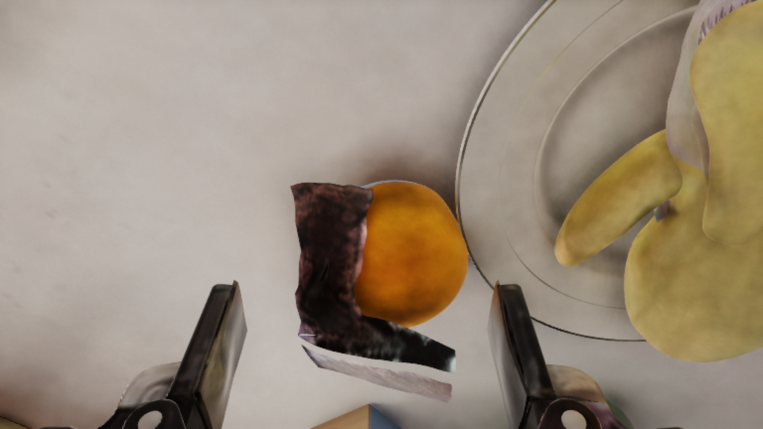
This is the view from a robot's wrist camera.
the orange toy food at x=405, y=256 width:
2.1 in
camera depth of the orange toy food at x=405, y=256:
5.6 in
